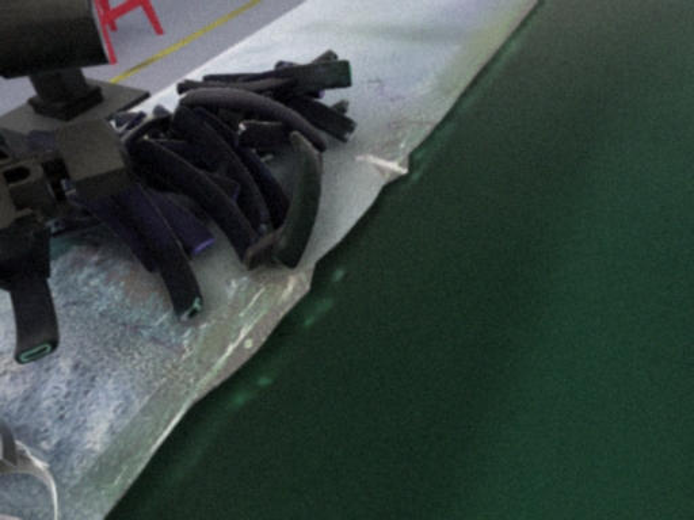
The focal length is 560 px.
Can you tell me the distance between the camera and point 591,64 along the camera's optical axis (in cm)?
68.1

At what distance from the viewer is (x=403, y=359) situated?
380 millimetres

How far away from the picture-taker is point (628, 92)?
621 millimetres

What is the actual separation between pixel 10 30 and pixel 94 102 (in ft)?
1.456

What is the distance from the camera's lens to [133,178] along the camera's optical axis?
37.8 centimetres

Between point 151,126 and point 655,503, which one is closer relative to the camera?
point 655,503

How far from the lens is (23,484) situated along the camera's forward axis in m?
0.323

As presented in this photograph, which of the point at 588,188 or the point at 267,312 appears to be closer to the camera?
the point at 267,312

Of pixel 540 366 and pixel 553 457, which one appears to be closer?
pixel 553 457

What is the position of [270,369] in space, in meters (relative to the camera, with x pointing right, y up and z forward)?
(-0.053, -0.075, 0.384)

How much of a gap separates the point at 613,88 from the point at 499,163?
0.204m

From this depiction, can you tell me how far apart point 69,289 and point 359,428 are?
0.263 metres

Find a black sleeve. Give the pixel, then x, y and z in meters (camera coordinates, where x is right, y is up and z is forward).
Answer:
[244,99], at (-0.091, 0.142, 0.492)

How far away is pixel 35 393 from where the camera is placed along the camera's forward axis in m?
0.370

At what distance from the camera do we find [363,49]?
29.31 inches

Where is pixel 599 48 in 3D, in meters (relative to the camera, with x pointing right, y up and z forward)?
(0.324, 0.272, 0.712)

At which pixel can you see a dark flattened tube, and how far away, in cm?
(29, 329), 36.3 cm

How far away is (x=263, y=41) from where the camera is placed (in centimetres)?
80.1

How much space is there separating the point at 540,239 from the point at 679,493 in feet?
0.702
